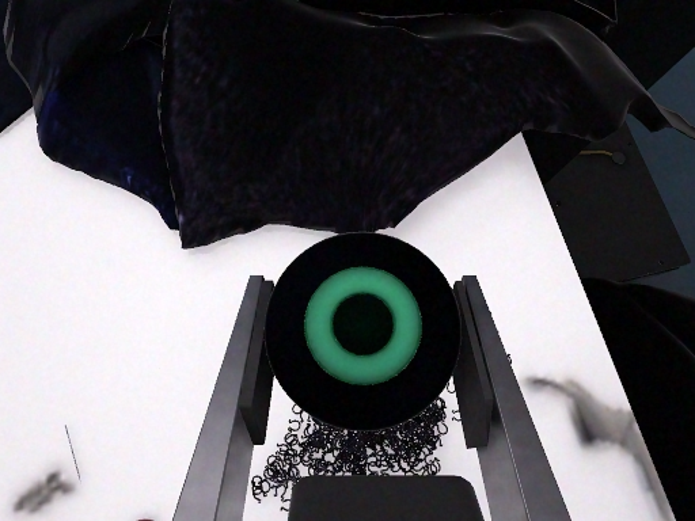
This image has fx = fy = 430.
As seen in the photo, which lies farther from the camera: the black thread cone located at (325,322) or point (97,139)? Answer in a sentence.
Given the black thread cone located at (325,322) and point (97,139), the farther one from the lens is point (97,139).
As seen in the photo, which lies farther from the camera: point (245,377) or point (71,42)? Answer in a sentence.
Given point (245,377) and point (71,42), the farther one from the lens is point (71,42).
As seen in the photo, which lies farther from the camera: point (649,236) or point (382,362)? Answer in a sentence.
Given point (649,236) and point (382,362), the farther one from the lens is point (649,236).
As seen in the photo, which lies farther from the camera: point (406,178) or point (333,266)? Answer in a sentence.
Given point (406,178) and point (333,266), the farther one from the lens is point (406,178).
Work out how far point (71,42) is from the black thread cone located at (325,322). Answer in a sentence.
The Euclidean distance from point (71,42) to the black thread cone located at (325,322) measures 11.5 in.
